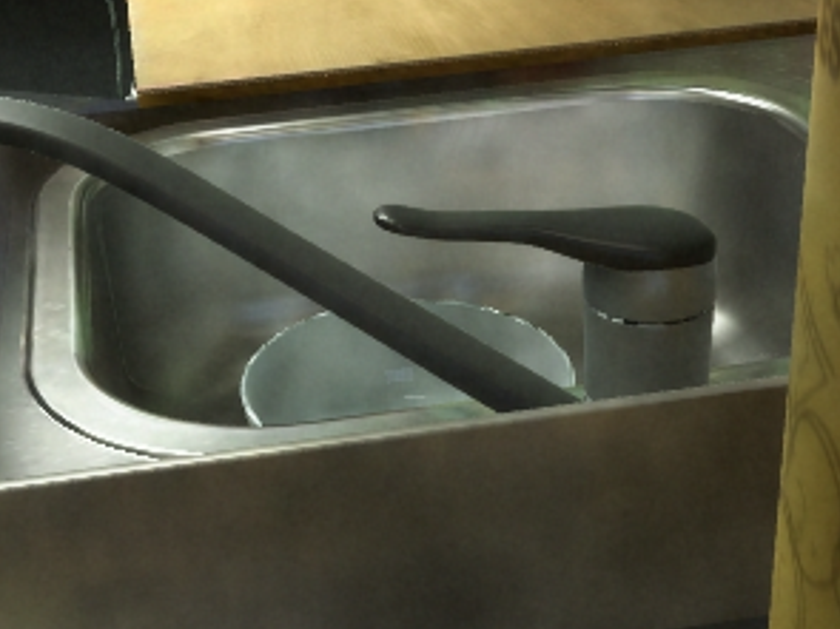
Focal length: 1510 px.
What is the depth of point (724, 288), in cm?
95.2
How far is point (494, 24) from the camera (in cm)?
105.0
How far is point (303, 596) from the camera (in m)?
0.488
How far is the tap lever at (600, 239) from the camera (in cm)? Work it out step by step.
Real span ≈ 9.8 cm
Edges: (416, 239), (714, 239)
Span in the image = 714 − 416 = 298 px
Distance = focal length × real span / span in the image = 1510 × 9.8 / 298 = 49.7 cm
